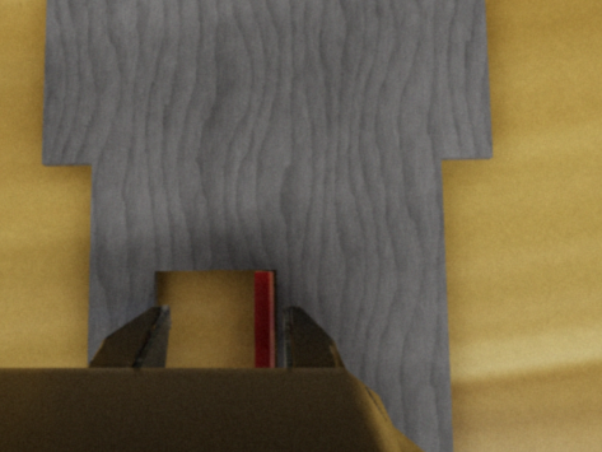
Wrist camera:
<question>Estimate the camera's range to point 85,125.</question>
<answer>17.5 cm</answer>
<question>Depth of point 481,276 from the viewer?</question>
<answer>17.8 cm</answer>
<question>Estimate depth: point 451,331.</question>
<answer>17.6 cm</answer>
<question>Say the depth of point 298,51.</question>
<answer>17.7 cm</answer>
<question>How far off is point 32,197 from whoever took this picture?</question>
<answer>17.8 cm</answer>
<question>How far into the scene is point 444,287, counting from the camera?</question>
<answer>17.3 cm</answer>
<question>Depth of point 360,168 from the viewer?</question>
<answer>17.5 cm</answer>
